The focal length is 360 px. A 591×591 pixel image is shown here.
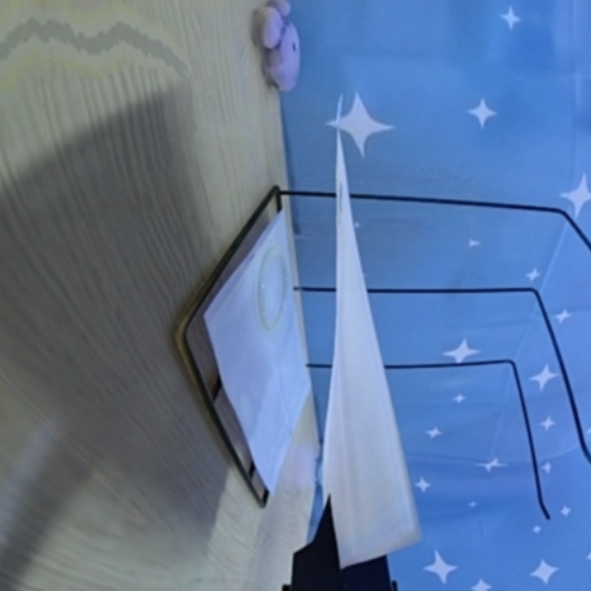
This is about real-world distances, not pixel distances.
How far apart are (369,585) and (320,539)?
0.073 feet

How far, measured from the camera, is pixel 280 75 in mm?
282

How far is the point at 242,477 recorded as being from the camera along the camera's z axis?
283 millimetres

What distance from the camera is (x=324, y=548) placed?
90 mm

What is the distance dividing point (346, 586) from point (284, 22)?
1.200 ft

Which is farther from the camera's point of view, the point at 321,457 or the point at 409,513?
the point at 321,457

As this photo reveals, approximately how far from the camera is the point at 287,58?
10.64 inches

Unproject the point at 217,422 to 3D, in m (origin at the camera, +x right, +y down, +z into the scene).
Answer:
(-0.052, 0.086, 0.231)

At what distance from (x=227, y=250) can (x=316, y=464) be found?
2.026 ft

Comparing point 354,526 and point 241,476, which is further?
point 241,476

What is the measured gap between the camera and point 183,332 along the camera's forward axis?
0.185 meters

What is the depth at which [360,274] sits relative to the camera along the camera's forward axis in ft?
0.187

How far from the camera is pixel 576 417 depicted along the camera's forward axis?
22.2 centimetres

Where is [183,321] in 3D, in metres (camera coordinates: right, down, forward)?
(-0.059, 0.015, 0.187)

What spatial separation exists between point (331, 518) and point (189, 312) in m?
0.128

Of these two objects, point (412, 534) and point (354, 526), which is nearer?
point (412, 534)

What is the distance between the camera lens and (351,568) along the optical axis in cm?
8.1
